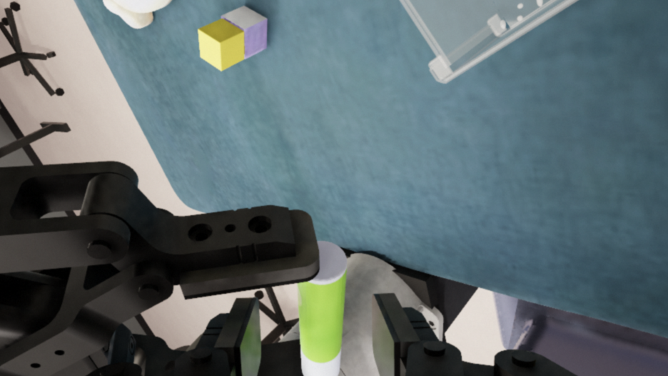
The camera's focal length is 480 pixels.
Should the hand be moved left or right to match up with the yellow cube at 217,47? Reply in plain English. Confirmed: left.
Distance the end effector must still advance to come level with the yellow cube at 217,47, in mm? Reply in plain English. 374 millimetres in the pointing direction.
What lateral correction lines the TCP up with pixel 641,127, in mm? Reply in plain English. Best guess: 229 millimetres to the right.
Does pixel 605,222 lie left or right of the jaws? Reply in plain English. My answer: right.
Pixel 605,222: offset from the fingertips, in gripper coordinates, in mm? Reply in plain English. The hand-frame displacement from the fingertips to pixel 605,222 is 240 millimetres to the right, 17 millimetres down and 238 millimetres forward.
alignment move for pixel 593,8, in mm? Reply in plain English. The offset is 184 millimetres to the right and 138 millimetres up.
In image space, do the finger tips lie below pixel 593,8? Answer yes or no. Yes.
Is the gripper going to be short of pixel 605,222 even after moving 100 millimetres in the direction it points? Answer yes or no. Yes.
